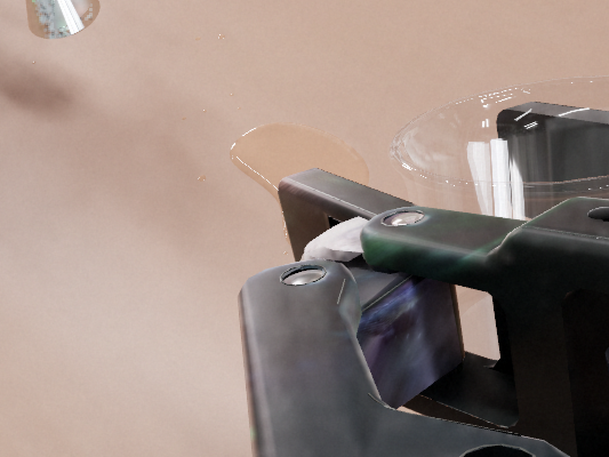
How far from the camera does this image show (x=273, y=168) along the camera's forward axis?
48.4 cm

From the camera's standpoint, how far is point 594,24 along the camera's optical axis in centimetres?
52.4

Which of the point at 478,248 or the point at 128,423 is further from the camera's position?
the point at 128,423

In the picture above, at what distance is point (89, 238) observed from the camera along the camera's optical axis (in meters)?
0.473

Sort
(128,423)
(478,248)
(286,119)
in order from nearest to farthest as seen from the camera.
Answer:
(478,248) → (128,423) → (286,119)

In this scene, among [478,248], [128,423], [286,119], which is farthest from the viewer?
[286,119]

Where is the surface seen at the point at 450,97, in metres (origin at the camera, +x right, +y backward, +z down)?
(0.085, -0.503, -0.076)

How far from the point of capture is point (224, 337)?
421mm

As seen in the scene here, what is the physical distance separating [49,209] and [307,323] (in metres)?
0.431

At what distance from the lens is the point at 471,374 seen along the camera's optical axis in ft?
0.383

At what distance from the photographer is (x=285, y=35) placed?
0.557 m

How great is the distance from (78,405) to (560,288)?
0.357 meters

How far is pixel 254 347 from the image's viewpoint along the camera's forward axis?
0.280 feet

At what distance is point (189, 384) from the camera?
1.336 feet

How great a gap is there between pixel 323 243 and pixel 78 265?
0.367 metres

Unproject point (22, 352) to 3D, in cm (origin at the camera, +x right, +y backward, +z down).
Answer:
(-15.0, -43.1, 6.6)

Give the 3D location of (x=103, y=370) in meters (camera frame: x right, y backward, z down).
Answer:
(-0.103, -0.418, 0.073)

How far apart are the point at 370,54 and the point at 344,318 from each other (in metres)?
0.462

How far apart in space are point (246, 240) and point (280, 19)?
18.4cm

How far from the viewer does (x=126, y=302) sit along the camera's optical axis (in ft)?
1.451

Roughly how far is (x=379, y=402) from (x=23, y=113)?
0.521 meters

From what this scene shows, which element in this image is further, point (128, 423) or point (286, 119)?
point (286, 119)
